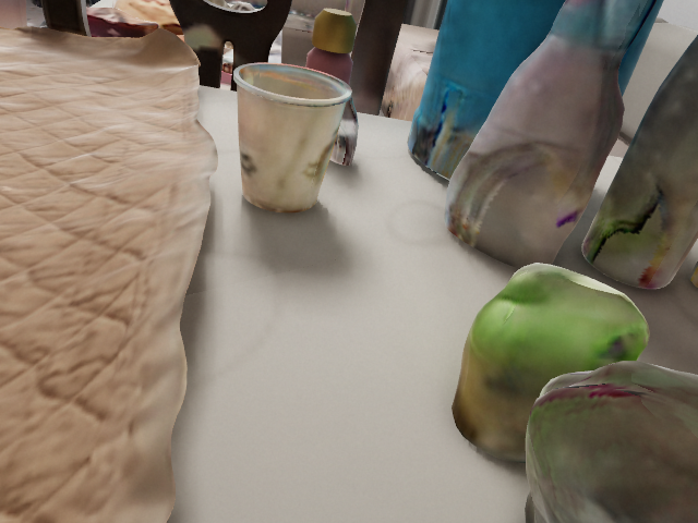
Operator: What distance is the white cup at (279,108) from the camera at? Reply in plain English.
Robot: It's roughly 31.5 cm from the lens.
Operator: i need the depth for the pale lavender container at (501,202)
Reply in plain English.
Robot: I'd say 34.8 cm.
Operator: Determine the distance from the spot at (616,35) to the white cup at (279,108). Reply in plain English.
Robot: Somewhere around 19.2 cm.
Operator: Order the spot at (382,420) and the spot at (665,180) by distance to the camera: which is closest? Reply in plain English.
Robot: The closer one is the spot at (382,420).
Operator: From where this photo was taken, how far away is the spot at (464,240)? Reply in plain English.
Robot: About 37.4 cm from the camera.
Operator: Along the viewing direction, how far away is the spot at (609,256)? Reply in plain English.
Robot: Roughly 36.4 cm.
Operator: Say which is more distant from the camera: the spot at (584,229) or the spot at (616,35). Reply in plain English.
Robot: the spot at (584,229)
